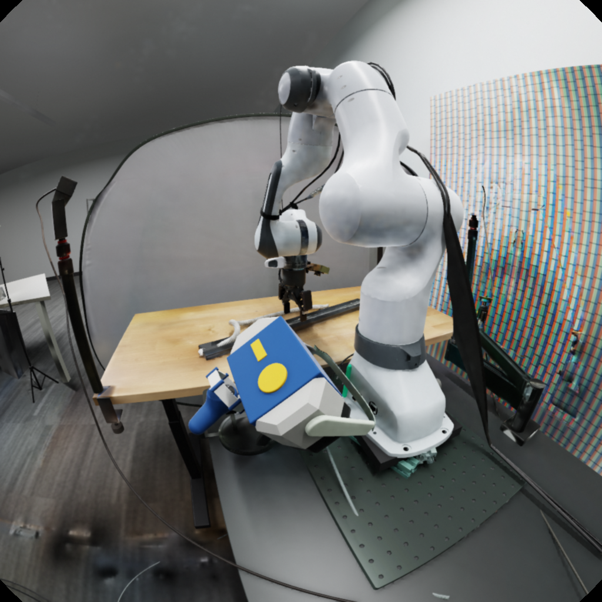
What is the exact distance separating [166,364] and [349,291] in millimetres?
871

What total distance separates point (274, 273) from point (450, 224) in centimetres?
108.3

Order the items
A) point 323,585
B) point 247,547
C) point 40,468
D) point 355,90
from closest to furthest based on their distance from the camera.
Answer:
point 323,585
point 247,547
point 355,90
point 40,468

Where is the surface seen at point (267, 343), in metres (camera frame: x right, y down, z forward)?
(-0.043, 0.053, 0.352)

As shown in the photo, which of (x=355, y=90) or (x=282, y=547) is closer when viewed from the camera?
(x=282, y=547)

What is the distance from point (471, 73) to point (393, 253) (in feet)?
4.89

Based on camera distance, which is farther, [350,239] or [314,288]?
[314,288]

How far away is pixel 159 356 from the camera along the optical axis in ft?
2.45

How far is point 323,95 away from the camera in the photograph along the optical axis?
0.42 metres

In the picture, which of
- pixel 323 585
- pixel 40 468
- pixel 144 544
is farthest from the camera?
pixel 40 468

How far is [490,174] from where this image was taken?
0.96 metres

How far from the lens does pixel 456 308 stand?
37.6 cm

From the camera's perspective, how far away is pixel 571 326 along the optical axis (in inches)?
26.86

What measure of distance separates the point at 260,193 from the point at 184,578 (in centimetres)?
164.0

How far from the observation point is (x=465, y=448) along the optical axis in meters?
0.39

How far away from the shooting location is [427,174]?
1.55 m

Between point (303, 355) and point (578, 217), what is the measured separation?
42.38 inches

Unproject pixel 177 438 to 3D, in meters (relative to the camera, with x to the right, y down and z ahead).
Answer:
(-0.484, 0.537, 0.944)

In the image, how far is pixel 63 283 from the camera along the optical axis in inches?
17.92

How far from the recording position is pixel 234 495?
1.113ft

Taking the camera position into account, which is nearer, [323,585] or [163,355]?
[323,585]

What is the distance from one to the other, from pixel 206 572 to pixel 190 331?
917 millimetres

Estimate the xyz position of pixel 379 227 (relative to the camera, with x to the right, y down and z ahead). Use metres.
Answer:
(0.094, -0.089, 0.324)
